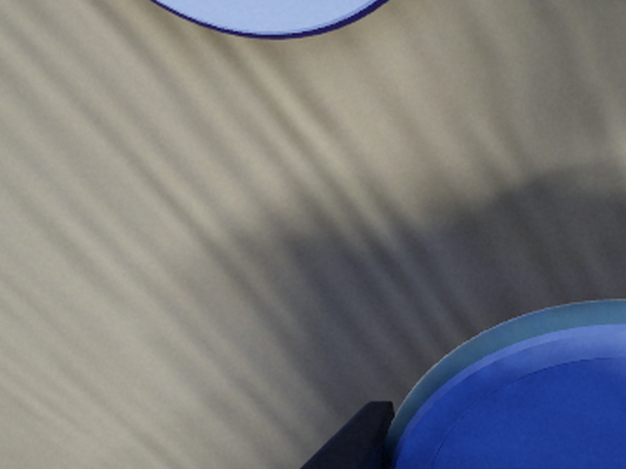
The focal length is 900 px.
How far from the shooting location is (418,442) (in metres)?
0.091

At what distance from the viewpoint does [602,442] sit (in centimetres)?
8.9

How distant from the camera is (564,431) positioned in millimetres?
89

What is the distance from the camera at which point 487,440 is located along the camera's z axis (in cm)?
9.1

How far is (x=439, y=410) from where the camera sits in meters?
0.088

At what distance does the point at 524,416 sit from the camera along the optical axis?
0.088m

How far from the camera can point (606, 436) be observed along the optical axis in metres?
0.088
